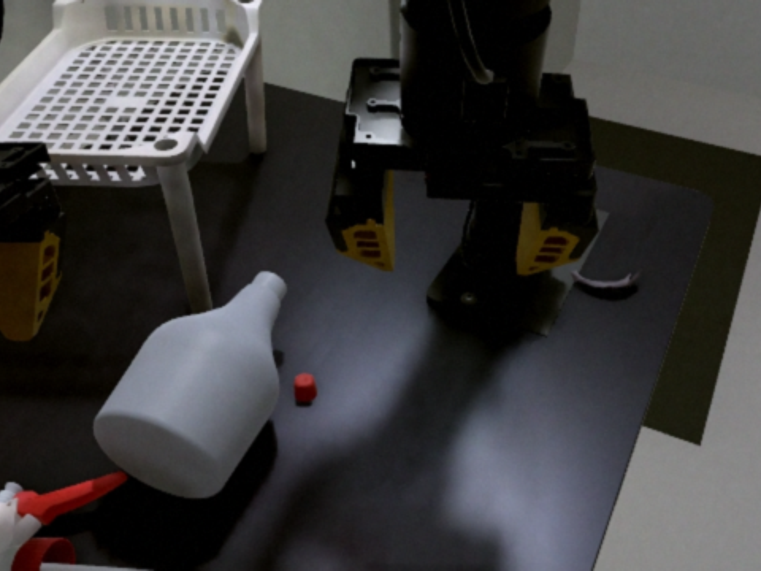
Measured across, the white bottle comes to 8.8 cm.
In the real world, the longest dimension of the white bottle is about 16.2 cm.
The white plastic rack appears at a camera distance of 68.9 cm.
